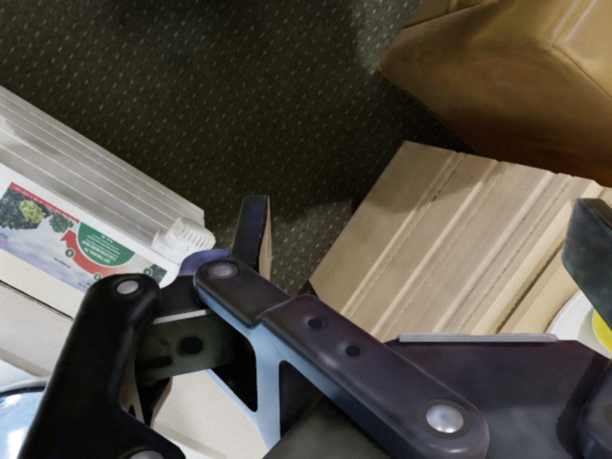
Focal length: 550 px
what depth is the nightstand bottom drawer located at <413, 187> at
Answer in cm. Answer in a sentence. The nightstand bottom drawer located at <413, 187> sits 105.3 cm from the camera.
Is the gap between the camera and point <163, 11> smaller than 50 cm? no
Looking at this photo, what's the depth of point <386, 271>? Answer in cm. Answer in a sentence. Looking through the camera, point <386, 271> is about 95.7 cm away.
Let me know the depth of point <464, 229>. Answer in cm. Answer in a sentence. Seen from the camera, point <464, 229> lies at a depth of 81.9 cm.
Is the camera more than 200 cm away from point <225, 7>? no
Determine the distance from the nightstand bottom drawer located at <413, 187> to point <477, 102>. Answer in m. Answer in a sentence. Measured in 3D, the distance from the nightstand bottom drawer located at <413, 187> to point <477, 102> is 0.195 m.
